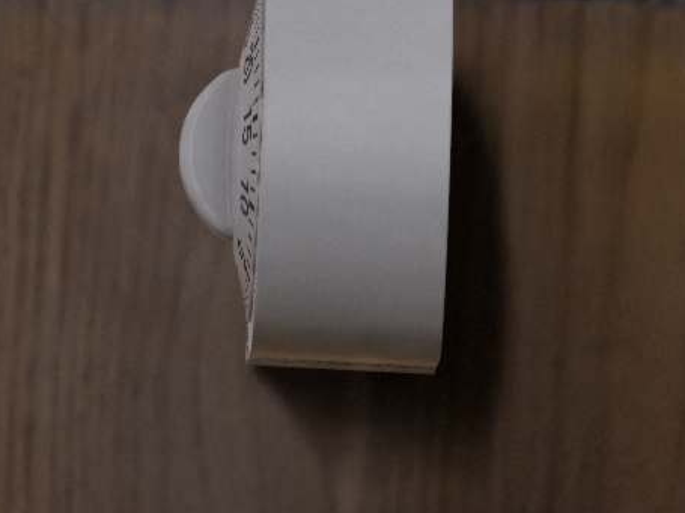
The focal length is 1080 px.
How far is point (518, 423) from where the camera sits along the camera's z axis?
0.835 feet

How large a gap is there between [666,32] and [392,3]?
109 millimetres

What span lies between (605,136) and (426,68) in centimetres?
9.8

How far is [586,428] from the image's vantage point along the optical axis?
0.831 ft

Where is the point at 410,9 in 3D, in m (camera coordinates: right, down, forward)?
(0.012, -0.041, 0.185)

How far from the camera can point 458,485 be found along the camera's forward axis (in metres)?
0.253

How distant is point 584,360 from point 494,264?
3.2 cm

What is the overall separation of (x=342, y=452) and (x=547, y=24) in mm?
116

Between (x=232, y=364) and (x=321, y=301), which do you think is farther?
(x=232, y=364)

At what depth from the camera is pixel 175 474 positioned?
259 mm

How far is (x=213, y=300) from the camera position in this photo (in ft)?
0.869

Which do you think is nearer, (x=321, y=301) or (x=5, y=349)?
(x=321, y=301)

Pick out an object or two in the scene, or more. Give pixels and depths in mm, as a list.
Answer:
- white timer [360,283]: 187 mm

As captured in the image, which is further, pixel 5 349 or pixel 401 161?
pixel 5 349

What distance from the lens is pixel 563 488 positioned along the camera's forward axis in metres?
0.251

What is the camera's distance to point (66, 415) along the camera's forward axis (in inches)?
10.35

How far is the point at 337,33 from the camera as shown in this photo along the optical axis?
0.184 metres

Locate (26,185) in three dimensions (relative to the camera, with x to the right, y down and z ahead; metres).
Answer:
(-0.076, -0.016, 0.273)
